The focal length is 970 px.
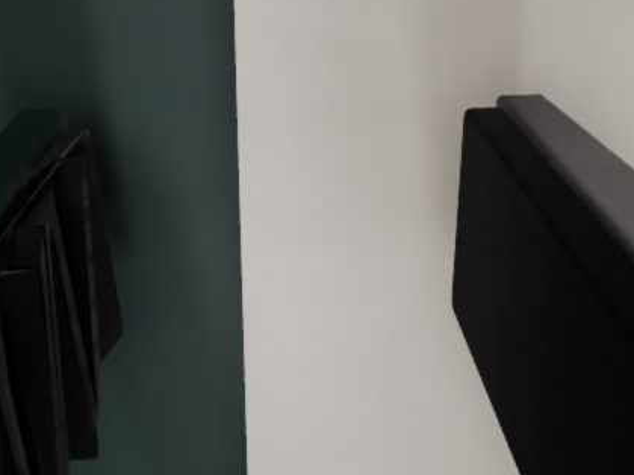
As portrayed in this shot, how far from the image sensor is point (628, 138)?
9.3 cm

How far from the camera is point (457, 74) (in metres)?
0.090

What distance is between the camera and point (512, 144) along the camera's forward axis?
0.242 feet

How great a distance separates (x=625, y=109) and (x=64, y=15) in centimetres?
5.2

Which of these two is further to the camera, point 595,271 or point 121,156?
point 121,156

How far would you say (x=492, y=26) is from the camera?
0.289ft

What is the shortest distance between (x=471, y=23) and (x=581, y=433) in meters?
0.045

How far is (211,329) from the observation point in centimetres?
10.1

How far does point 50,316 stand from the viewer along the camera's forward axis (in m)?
0.062

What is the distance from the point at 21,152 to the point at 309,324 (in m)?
0.038

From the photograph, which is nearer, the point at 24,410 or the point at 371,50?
the point at 24,410

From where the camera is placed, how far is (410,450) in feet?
0.347

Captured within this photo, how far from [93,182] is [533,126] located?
3.5 cm

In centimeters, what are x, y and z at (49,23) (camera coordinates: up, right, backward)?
(1.9, -2.4, -8.8)

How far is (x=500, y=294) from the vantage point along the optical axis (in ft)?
0.236

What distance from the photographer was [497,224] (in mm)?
73

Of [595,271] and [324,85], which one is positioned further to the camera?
[324,85]

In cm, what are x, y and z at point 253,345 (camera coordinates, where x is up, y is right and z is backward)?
(-1.1, -0.7, -9.9)

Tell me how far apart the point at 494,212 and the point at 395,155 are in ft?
0.067

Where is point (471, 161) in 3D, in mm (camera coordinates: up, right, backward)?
(6, 13, -81)
